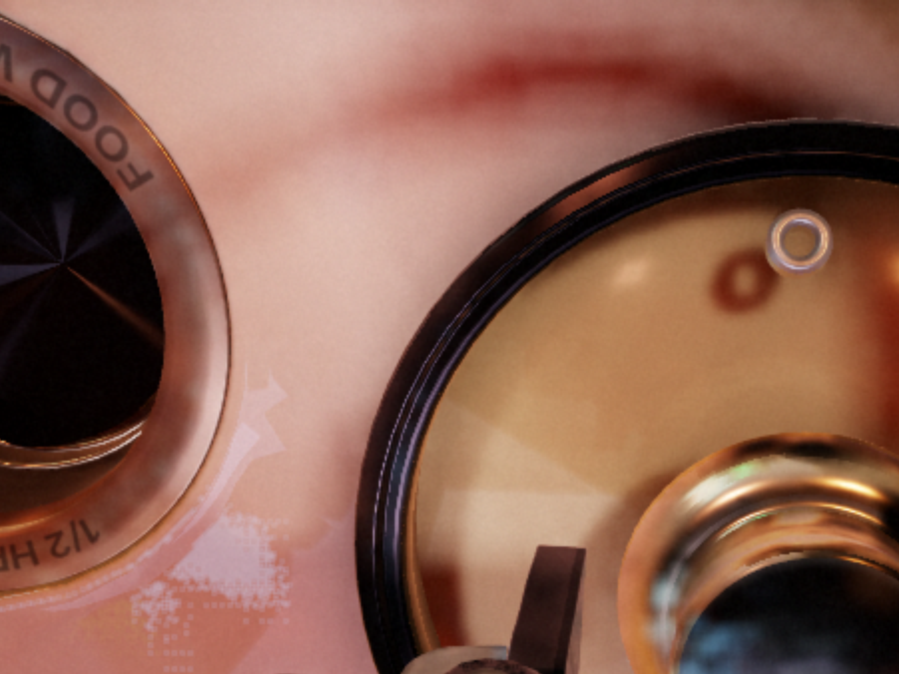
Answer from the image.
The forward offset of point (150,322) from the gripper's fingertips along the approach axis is 95 millimetres.
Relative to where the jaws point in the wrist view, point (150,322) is 23 millimetres up.
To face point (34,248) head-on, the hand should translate 167 millimetres left and 40 millimetres up.
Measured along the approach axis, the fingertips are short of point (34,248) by 97 millimetres.
